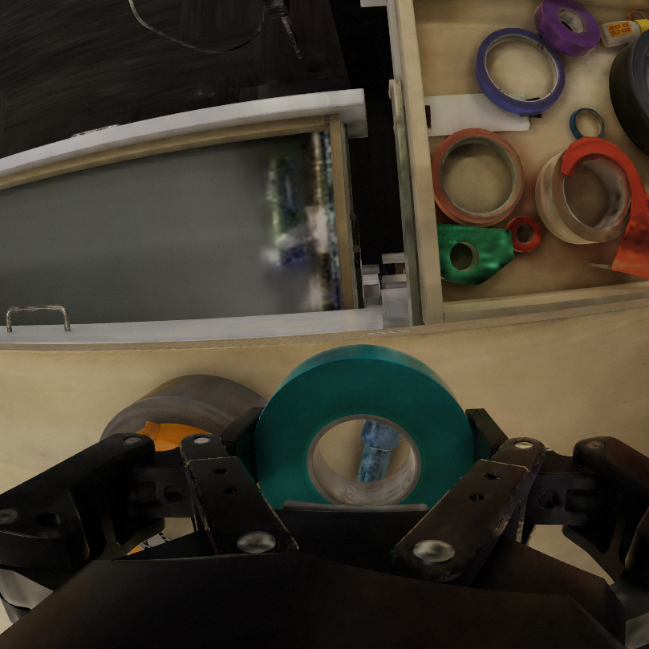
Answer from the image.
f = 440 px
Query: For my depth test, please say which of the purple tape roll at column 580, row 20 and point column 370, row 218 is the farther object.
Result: point column 370, row 218
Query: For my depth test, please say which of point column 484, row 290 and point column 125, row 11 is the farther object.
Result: point column 125, row 11
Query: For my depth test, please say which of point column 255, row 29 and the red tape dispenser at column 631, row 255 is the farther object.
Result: point column 255, row 29
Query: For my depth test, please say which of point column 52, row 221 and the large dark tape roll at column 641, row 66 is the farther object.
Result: point column 52, row 221
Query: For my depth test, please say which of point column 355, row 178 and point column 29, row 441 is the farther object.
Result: point column 355, row 178
